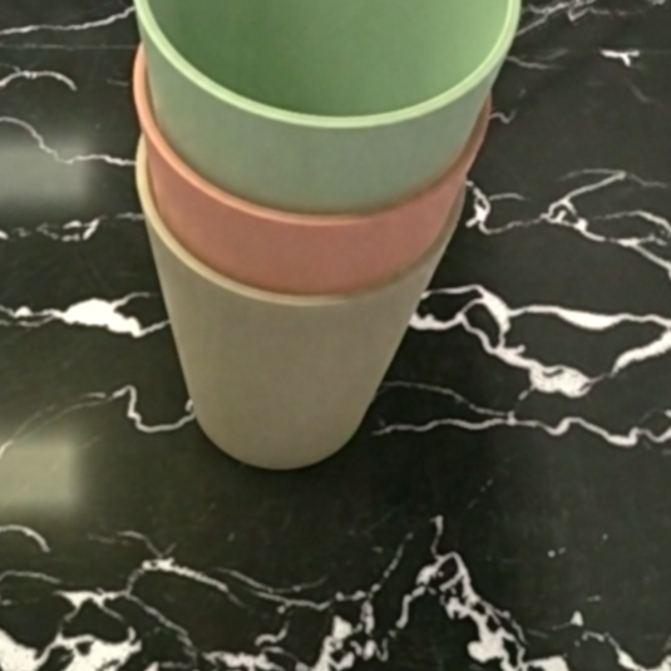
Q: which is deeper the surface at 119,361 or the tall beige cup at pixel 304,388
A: the surface at 119,361
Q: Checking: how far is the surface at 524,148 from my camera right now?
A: 53.6 cm
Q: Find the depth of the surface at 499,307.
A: 49.7 cm
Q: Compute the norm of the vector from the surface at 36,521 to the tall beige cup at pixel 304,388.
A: 11.1 cm
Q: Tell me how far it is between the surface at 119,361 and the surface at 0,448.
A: 5.0 cm
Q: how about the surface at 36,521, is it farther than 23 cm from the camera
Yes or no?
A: yes
